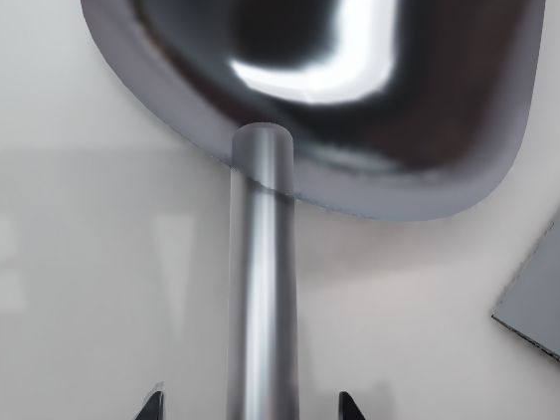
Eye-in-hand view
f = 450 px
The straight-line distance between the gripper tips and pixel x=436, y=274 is 90 millimetres.
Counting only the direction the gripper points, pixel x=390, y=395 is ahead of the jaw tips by 36 millimetres.
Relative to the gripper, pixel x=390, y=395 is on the right.
